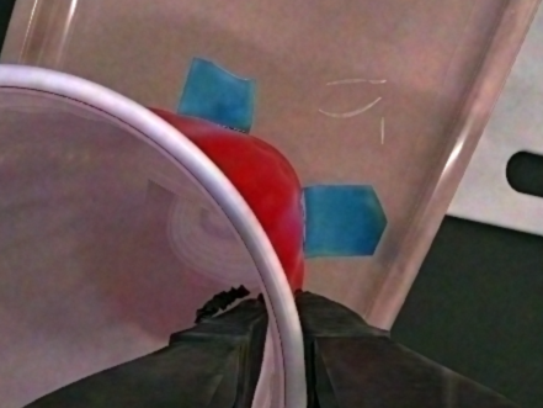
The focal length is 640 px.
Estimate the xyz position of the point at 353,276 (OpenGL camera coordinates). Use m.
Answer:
(0.027, -0.024, -0.213)

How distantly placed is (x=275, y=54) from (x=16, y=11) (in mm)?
83

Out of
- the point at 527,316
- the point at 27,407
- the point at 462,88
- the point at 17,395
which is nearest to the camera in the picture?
the point at 27,407

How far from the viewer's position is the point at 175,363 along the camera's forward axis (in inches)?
3.61

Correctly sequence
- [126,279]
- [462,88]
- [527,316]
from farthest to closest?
[527,316] → [126,279] → [462,88]

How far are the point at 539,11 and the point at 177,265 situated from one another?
0.24m

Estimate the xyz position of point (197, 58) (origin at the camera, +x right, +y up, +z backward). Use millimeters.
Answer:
(-24, 47, -207)

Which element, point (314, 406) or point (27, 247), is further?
point (27, 247)

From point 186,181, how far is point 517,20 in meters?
0.11

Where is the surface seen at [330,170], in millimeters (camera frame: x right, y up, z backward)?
(19, 11, -207)

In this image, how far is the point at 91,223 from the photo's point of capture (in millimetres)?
198

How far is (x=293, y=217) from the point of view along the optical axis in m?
0.15

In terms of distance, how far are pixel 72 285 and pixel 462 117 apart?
0.12m

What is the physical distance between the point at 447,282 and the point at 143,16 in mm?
208

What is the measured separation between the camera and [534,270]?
0.34 m

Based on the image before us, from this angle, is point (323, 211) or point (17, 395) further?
point (323, 211)

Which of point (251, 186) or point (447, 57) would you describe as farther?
point (447, 57)

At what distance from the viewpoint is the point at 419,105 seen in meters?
0.20

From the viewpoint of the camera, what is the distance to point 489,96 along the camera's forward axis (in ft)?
0.60

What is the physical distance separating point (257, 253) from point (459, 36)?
0.407 ft

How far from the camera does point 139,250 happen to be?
22.1 cm

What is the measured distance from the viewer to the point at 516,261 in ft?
1.11

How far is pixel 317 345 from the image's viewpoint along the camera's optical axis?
96mm
